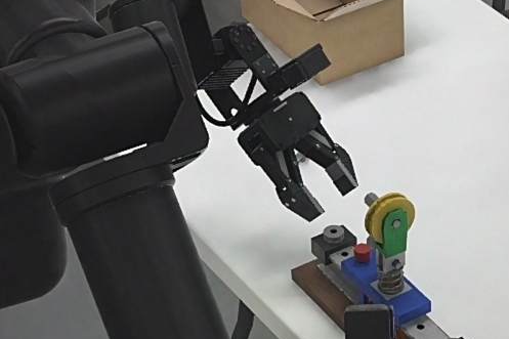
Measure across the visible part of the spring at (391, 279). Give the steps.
Real span ≈ 3.0 cm
Endpoints: (378, 279), (404, 279)
Span in the image = 404 - 378 = 26 px
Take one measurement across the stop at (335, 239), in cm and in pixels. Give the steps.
Real span ≈ 5.0 cm
Endpoints: (314, 255), (349, 229)
Span in the image = sqrt((349 - 314)^2 + (255 - 229)^2) = 44 px
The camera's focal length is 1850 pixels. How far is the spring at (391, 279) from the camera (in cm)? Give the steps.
Distance = focal length * real span / span in the image = 1850 * 3.0 / 26 = 213.5 cm
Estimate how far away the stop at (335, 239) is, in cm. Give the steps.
Distance = focal length * real span / span in the image = 1850 * 5.0 / 44 = 210.2 cm
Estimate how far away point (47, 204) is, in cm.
159.6
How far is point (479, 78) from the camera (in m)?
2.471
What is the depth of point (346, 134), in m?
2.380
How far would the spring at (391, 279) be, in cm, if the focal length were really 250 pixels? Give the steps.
Distance = focal length * real span / span in the image = 250 * 3.0 / 26 = 28.8 cm
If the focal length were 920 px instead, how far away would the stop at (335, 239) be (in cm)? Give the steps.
Distance = focal length * real span / span in the image = 920 * 5.0 / 44 = 104.5 cm
